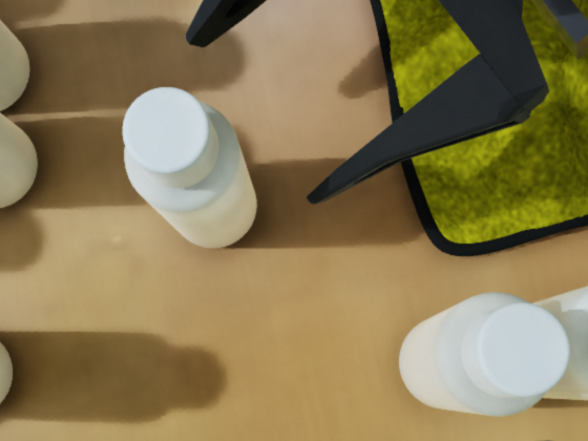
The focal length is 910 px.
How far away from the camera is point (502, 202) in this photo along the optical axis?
0.38 meters

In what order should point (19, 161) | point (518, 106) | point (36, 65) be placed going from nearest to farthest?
point (518, 106), point (19, 161), point (36, 65)

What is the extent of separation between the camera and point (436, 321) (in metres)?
0.30

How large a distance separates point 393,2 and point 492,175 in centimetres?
8.5

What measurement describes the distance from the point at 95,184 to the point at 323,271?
0.340 ft

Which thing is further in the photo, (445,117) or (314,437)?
(314,437)

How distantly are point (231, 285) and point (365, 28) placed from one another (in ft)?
0.41

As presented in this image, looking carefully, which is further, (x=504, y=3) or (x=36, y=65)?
(x=36, y=65)

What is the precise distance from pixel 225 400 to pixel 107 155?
115mm

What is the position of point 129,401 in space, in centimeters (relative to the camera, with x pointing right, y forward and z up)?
(-6.8, 37.2, -7.5)

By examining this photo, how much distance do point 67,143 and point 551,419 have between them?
23.3cm

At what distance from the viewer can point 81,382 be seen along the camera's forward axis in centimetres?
37.4

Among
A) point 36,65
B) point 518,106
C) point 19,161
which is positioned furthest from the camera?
point 36,65

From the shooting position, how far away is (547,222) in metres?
0.37

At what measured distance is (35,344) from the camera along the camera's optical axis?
0.38 m

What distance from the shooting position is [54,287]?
380 millimetres

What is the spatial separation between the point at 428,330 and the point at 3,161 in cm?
17.1

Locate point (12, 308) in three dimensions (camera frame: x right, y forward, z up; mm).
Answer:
(-118, 379, -37)

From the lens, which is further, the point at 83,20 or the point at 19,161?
the point at 83,20

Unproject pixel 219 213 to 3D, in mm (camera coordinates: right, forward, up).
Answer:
(-25, 306, 2)

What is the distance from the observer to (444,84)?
267mm

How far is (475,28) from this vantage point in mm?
261

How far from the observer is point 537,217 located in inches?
14.69
